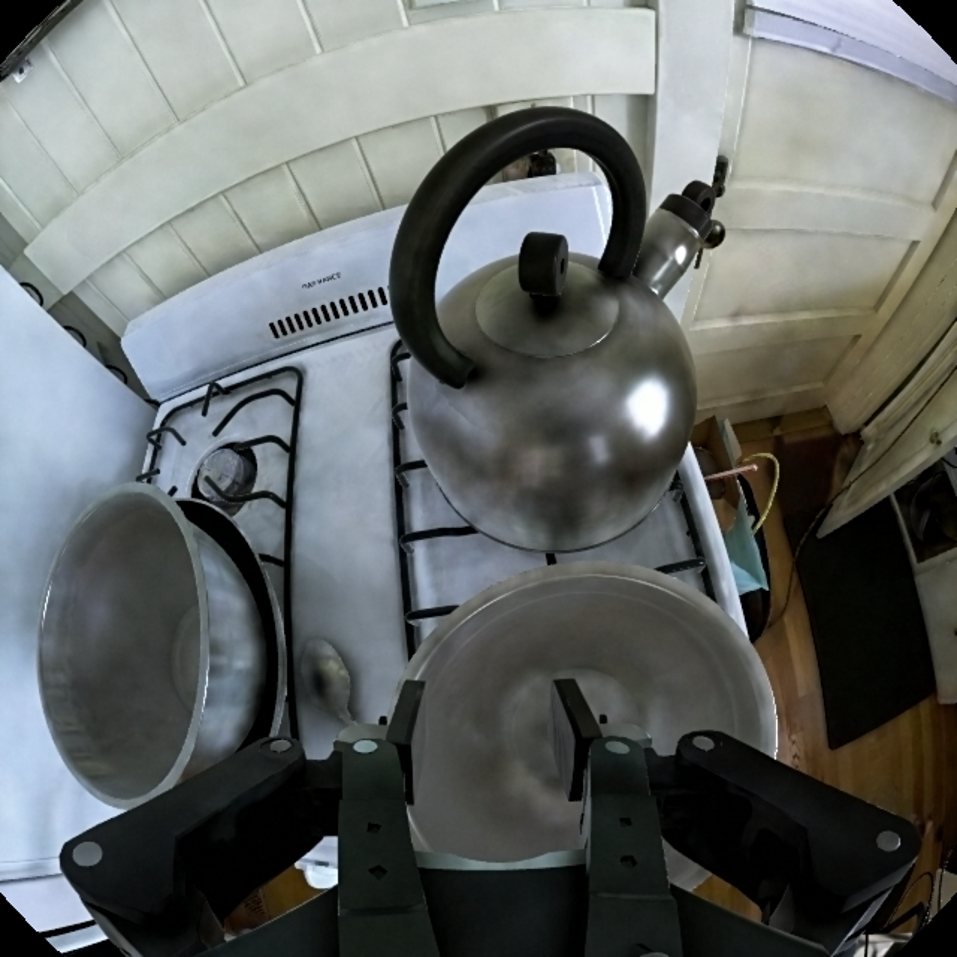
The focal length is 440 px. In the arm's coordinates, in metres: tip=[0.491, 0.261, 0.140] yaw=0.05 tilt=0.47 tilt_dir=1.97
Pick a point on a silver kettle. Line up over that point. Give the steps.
Silver kettle: at (595, 419)
Where the gripper would land: (522, 684)
Error right in the image ≈ 0.046 m
Error up in the image ≈ 0.116 m
Image right, in the arm's axes = (cos(yaw), sin(yaw)) = (cos(0.05), sin(0.05)) = (0.999, 0.050)
Image up, in the arm's axes = (-sin(yaw), cos(yaw)) = (-0.050, 0.999)
Move = error right × image right + error up × image up = 0.046 × (0.999, 0.050) + 0.116 × (-0.050, 0.999) = (0.040, 0.118) m
New position = tip + move = (0.491, 0.261) + (0.040, 0.118) = (0.531, 0.379) m
Length of the move = √(0.040² + 0.118²) = 0.125 m
Lined up already (within 0.02 m)? 0.125 ≥ 0.02, so no
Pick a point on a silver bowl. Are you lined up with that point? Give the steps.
Silver bowl: at (117, 601)
Where the gripper would land: (522, 684)
Error right in the image ≈ -0.334 m
Error up in the image ≈ 0.031 m
Image right, in the arm's axes = (cos(yaw), sin(yaw)) = (cos(0.05), sin(0.05)) = (0.999, 0.050)
Image up, in the arm's axes = (-sin(yaw), cos(yaw)) = (-0.050, 0.999)
Move = error right × image right + error up × image up = -0.334 × (0.999, 0.050) + 0.031 × (-0.050, 0.999) = (-0.335, 0.014) m
New position = tip + move = (0.491, 0.261) + (-0.335, 0.014) = (0.156, 0.275) m
Length of the move = √((-0.335)² + 0.014²) = 0.335 m
Lined up (within 0.02 m)? 0.335 ≥ 0.02, so no
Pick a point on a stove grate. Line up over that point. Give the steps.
Stove grate: at (408, 615)
Where the gripper would land: (522, 684)
Error right in the image ≈ -0.077 m
Error up in the image ≈ 0.047 m
Image right, in the arm's axes = (cos(yaw), sin(yaw)) = (cos(0.05), sin(0.05)) = (0.999, 0.050)
Image up, in the arm's axes = (-sin(yaw), cos(yaw)) = (-0.050, 0.999)
Move = error right × image right + error up × image up = -0.077 × (0.999, 0.050) + 0.047 × (-0.050, 0.999) = (-0.079, 0.043) m
New position = tip + move = (0.491, 0.261) + (-0.079, 0.043) = (0.412, 0.304) m
Length of the move = √((-0.079)² + 0.043²) = 0.090 m
Lined up already (within 0.02 m)? 0.090 ≥ 0.02, so no
